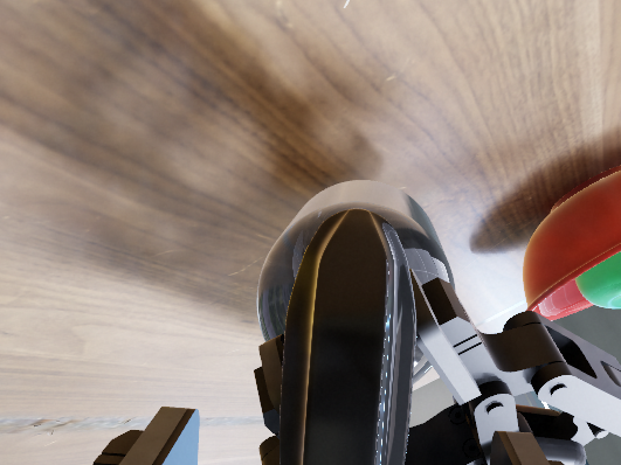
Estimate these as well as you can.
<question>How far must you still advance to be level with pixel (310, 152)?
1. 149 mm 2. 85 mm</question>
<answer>1.</answer>
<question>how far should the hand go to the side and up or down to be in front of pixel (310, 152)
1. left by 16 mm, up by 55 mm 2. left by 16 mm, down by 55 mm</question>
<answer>1.</answer>
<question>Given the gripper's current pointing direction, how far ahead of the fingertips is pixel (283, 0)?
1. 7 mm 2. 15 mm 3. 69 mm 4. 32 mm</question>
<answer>3.</answer>
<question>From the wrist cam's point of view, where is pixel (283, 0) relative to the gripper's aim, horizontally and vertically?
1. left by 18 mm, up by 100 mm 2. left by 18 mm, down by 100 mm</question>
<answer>1.</answer>
